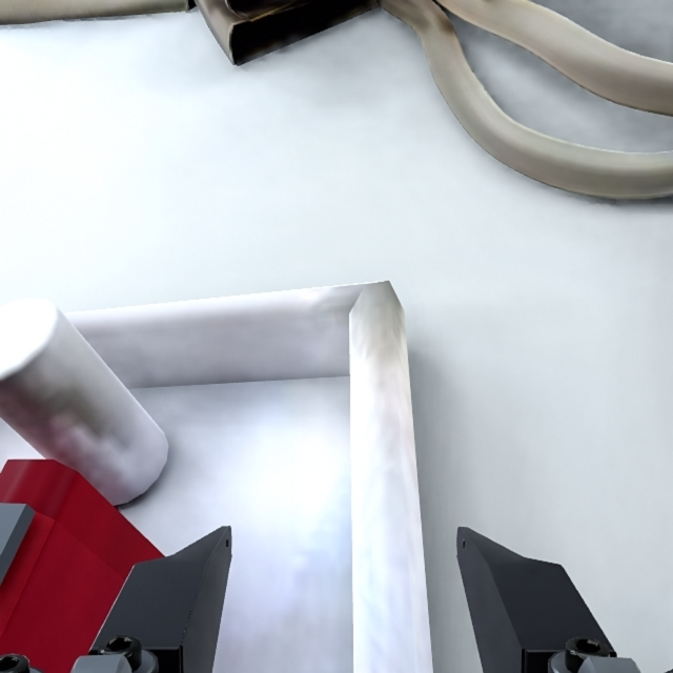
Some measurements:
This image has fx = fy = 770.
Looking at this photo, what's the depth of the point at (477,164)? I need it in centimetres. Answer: 34.8 cm.
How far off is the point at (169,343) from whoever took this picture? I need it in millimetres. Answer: The point at (169,343) sits about 293 mm away.
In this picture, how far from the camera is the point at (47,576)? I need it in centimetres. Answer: Somewhere near 18.8 cm.
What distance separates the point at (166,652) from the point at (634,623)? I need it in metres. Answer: The distance is about 0.144 m.
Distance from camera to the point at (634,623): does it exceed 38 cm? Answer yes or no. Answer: No
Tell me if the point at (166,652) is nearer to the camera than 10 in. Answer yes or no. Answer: Yes
